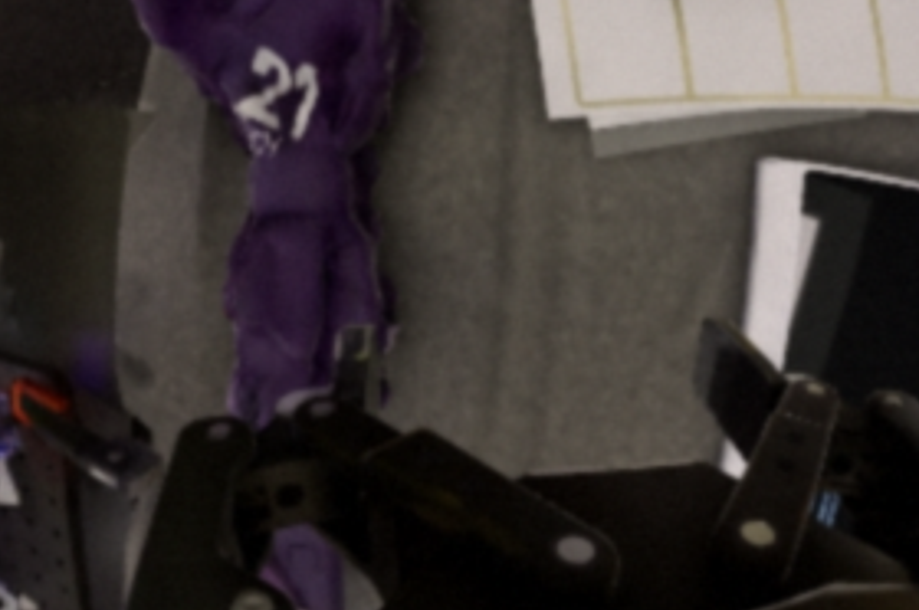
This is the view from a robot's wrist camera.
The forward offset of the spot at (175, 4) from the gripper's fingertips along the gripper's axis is 10 cm.
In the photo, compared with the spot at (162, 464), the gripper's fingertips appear higher.
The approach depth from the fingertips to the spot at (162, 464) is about 12 cm.
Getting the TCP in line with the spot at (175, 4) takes 12 cm left and 10 cm up.
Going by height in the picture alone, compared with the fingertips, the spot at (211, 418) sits lower.
